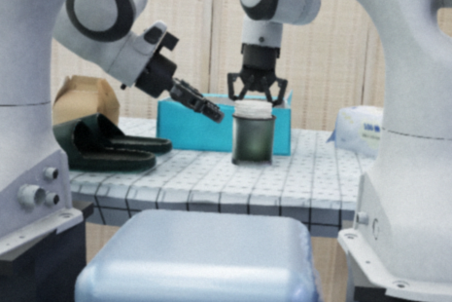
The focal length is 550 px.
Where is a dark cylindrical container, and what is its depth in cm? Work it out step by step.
Location: (259, 149)
Endpoints: (252, 167), (254, 118)
Span in the image = sqrt((254 - 252)^2 + (167 - 118)^2) = 49 px
Actual span ≈ 9.4 cm
Depth = focal length * actual span / span in the image = 550 * 9.4 / 49 = 105.5 cm
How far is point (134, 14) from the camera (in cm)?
84.7
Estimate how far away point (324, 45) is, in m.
1.65
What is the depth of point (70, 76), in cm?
155.2
